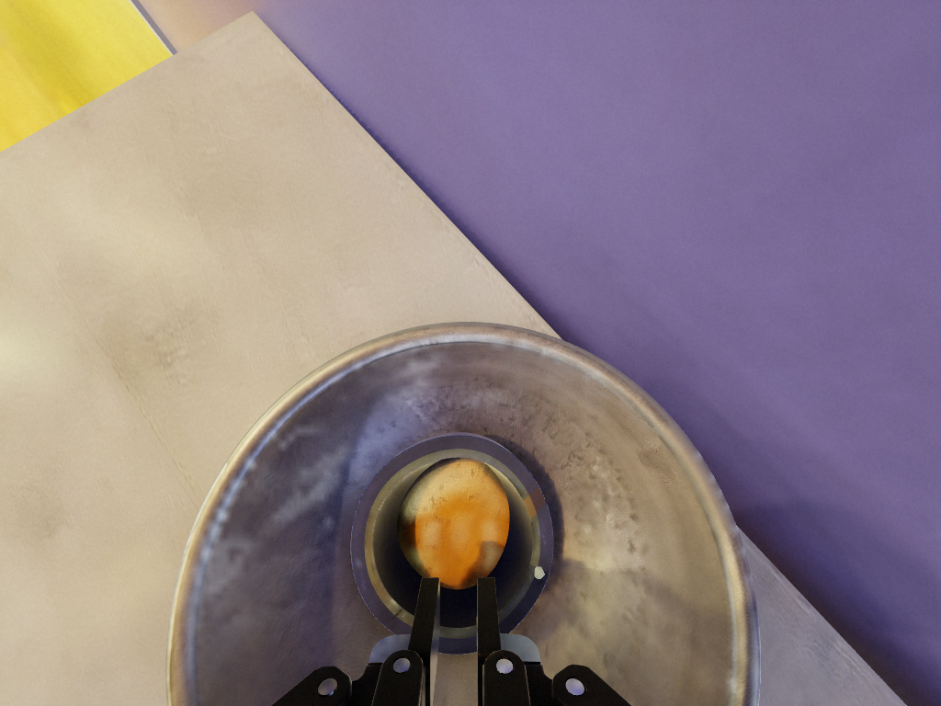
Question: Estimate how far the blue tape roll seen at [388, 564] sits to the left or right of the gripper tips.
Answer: Left by 3.5 centimeters

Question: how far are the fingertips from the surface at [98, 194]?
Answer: About 33.7 centimeters

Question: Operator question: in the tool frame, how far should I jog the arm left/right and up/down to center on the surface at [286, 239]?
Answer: Left by 11.7 centimeters, then up by 17.7 centimeters

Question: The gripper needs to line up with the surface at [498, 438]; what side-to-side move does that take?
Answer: Right by 2.1 centimeters

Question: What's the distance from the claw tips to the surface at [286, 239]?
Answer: About 23.0 centimeters

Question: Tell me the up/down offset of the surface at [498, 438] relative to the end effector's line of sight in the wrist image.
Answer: Up by 5.3 centimeters

